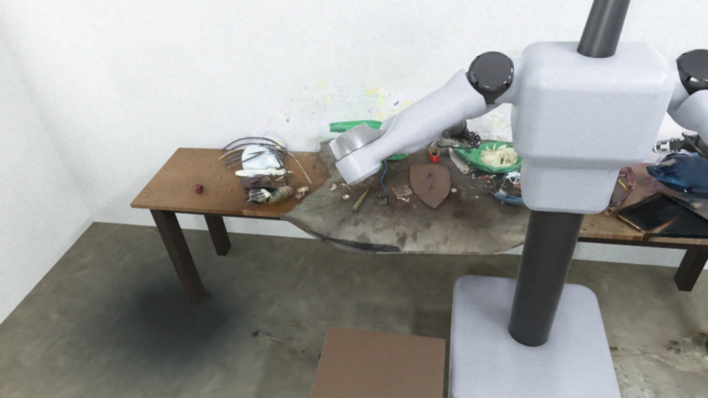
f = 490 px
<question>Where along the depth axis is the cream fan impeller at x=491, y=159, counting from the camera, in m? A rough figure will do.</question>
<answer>1.8 m</answer>
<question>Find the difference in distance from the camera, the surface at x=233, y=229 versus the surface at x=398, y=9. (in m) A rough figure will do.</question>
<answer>0.8 m</answer>
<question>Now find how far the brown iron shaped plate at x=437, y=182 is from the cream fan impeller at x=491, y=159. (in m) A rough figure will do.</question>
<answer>0.2 m</answer>
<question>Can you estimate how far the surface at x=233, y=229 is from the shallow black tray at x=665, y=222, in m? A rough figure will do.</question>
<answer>1.8 m</answer>
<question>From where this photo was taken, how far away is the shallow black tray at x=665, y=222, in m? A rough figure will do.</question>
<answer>1.5 m</answer>
